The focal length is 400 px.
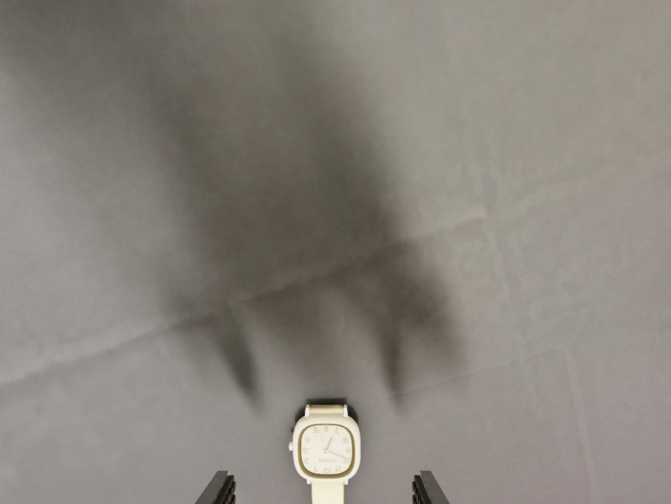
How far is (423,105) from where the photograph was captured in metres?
0.165

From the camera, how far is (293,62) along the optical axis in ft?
0.526

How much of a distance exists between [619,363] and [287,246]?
0.178 metres

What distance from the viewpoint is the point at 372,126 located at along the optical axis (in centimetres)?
16.8

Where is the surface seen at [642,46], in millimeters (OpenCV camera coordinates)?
(122, -82, 159)

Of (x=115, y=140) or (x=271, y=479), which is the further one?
(x=271, y=479)

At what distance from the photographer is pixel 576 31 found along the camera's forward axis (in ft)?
0.515

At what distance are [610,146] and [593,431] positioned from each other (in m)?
0.151

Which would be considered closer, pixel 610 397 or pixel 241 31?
pixel 241 31

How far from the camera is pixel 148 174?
17.4 centimetres

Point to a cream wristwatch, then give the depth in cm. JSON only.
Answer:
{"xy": [322, 465], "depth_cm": 20.1}

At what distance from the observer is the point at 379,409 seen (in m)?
0.212

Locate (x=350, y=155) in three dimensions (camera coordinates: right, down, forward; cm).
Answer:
(0.6, -4.1, 17.2)

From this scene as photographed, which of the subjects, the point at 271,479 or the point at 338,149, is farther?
the point at 271,479

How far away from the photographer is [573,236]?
183 mm

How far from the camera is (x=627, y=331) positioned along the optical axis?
0.198m

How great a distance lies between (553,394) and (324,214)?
0.503 feet

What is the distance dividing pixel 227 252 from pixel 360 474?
146 millimetres
